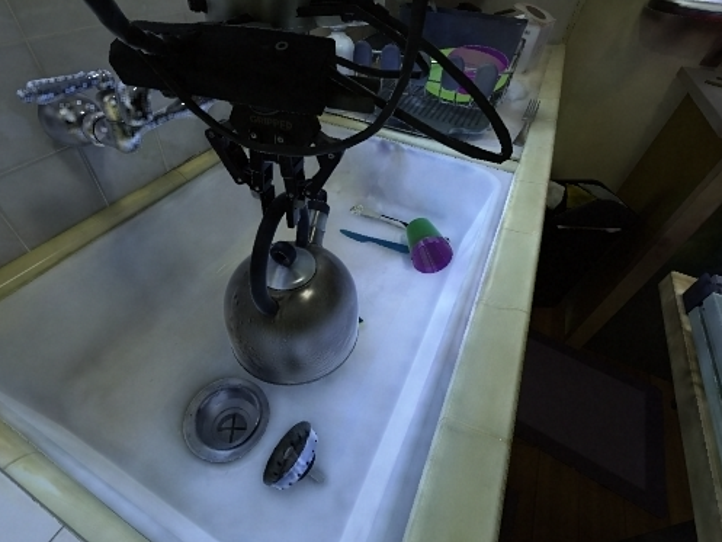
**Question:** Check: the spot at pixel x=186, y=496 nearer than 0.53 m to camera? Write 1 for yes and 0 for no.
**Answer:** 1

**Question:** Judge whether the sink drain strainer seen at x=295, y=445 lies more than 0.34 m away from the camera. Write 1 for yes and 0 for no.
**Answer:** 1

**Question:** Roughly how much farther back than the faucet lever seen at x=55, y=92 is the spot at pixel x=99, y=230? Tell me briefly.
**Answer:** I'd say 0.16 m.

**Question:** Can you estimate how far the sink drain strainer seen at x=295, y=445 is from the spot at pixel x=99, y=230? Tell me briefly.
**Answer:** Somewhere around 0.39 m.

**Question:** Distance of the purple cup seen at x=426, y=256 from the lens? Tell me briefly.
**Answer:** Close to 0.73 m.

**Question:** Distance from camera: which is greater, the spot at pixel x=439, y=271 or the steel kettle seen at x=299, y=346? Tell me briefly.
**Answer:** The spot at pixel x=439, y=271 lies farther out.

**Question:** From where the camera sits, does the spot at pixel x=284, y=512 lie nearer than the spot at pixel x=199, y=76? Write 1 for yes and 0 for no.
**Answer:** 0

